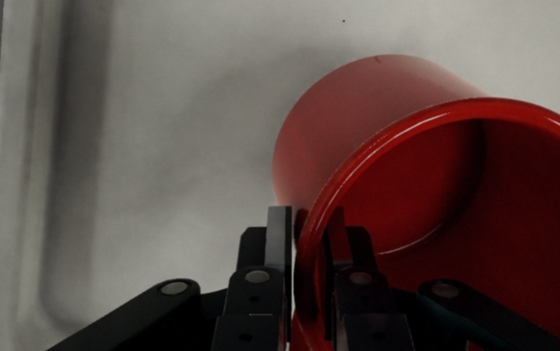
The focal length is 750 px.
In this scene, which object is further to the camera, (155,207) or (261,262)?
(155,207)

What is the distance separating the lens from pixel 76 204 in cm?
31.0

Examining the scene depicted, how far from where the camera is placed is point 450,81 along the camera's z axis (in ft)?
0.71

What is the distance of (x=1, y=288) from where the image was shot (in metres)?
0.29

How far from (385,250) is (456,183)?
0.04m

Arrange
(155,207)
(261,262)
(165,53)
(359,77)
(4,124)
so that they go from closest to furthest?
(261,262), (359,77), (4,124), (165,53), (155,207)

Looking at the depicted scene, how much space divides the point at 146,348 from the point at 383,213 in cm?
13.9

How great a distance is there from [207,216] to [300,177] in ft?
0.37

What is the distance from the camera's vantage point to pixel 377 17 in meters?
0.29

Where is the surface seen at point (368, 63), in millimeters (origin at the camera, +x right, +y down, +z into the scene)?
(29, -36, 239)

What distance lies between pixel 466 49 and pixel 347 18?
52 millimetres

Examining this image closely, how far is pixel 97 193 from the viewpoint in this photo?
309 millimetres

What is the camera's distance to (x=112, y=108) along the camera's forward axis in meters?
0.29

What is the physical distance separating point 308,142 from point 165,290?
0.241ft

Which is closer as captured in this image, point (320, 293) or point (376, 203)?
point (320, 293)

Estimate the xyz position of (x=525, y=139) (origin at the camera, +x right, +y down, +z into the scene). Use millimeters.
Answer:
(75, -11, 227)

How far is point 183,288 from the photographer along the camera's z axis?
163 mm

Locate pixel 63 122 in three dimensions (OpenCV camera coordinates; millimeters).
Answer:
(-85, -21, 295)

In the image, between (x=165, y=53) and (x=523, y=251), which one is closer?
(x=523, y=251)

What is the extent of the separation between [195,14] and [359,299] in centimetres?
16.0

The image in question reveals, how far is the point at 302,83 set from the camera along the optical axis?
301 millimetres

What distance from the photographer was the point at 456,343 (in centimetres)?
16.1

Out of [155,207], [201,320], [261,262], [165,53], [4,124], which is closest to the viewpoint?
[201,320]
